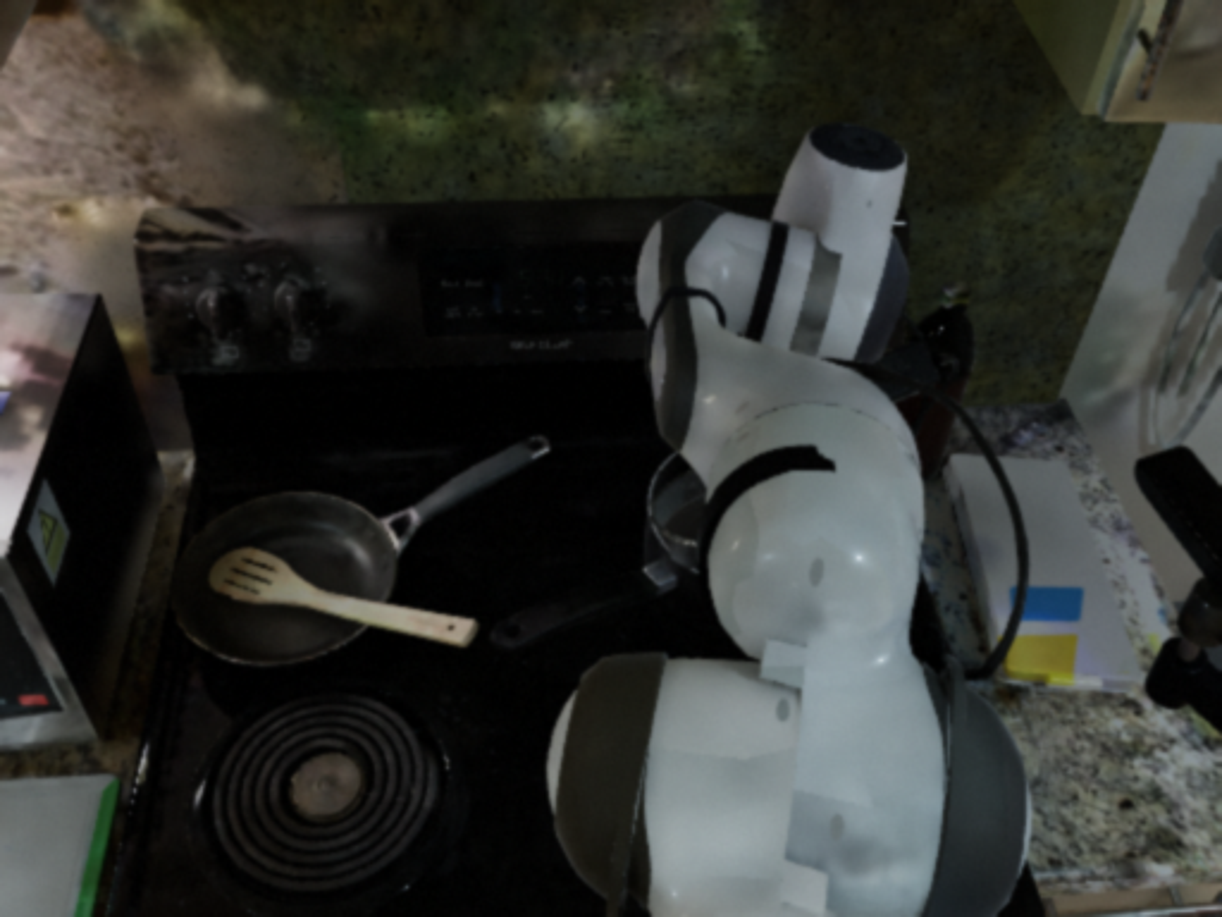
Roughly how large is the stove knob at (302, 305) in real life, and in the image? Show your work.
Physical size ≈ 4.7 cm
Edge pixels: (282, 281), (314, 320)
Apparent size = √((314 - 282)² + (320 - 281)²) = 50 px
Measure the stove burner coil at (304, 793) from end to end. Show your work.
Physical size ≈ 19.1 cm
Edge pixels: (212, 799), (436, 786)
Apparent size = √((436 - 212)² + (799 - 786)²) = 224 px
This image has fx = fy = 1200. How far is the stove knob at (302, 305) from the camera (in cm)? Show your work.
Depth = focal length · physical size / apparent size = 1200 · 4.7 / 50 = 112.8 cm
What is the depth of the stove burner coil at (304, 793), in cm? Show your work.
Depth = focal length · physical size / apparent size = 1200 · 19.1 / 224 = 102.3 cm
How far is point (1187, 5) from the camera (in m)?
0.781
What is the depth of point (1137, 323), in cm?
147.3
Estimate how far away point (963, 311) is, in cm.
125.7
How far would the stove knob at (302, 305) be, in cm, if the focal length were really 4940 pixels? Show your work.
Depth = focal length · physical size / apparent size = 4940 · 4.7 / 50 = 464.4 cm
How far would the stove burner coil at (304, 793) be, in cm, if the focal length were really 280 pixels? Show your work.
Depth = focal length · physical size / apparent size = 280 · 19.1 / 224 = 23.9 cm
